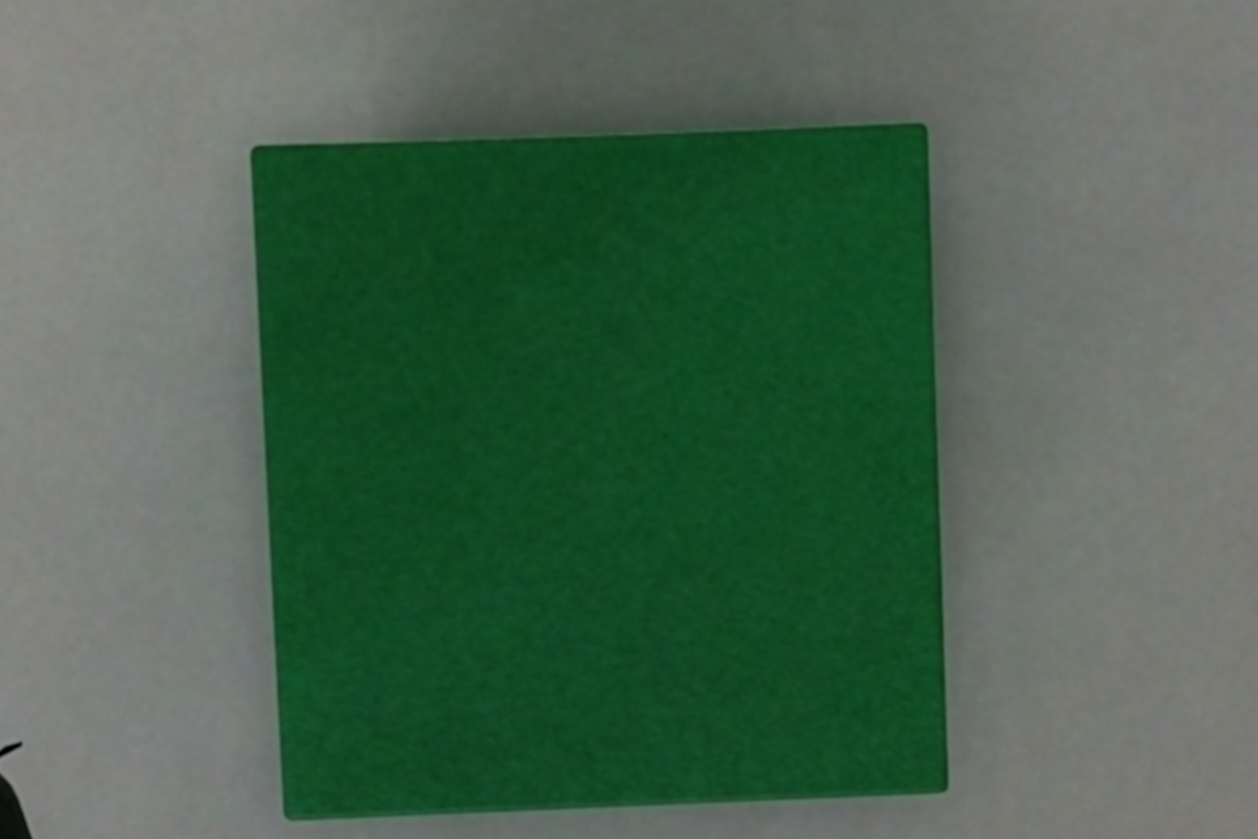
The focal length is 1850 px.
10 centimeters wide hole, the green cube pass or not
(yes/no) Answer: Yes.
Can you tell how far the green cube is from the camera? In cm, please. No need to be exact. Answer: I'd say 14 centimeters.
